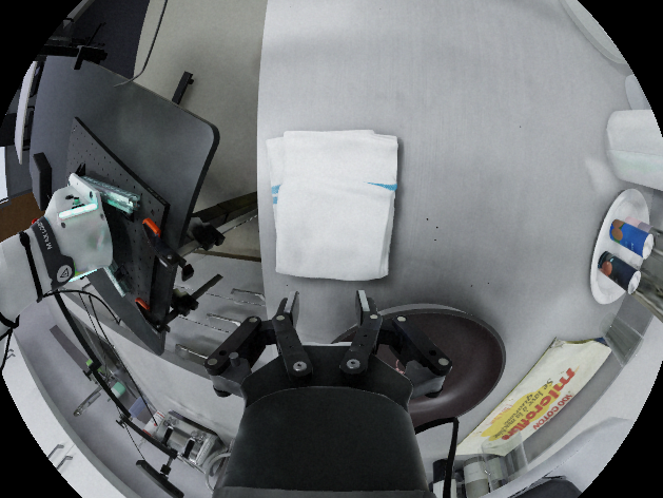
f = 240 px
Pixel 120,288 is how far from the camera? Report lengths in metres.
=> 0.369
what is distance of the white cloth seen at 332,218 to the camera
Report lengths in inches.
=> 11.4
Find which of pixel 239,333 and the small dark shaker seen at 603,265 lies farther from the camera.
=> small dark shaker seen at 603,265
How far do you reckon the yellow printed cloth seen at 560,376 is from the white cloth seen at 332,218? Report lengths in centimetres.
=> 63.7
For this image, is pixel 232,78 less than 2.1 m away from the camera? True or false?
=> true
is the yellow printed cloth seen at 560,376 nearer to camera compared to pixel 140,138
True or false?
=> false
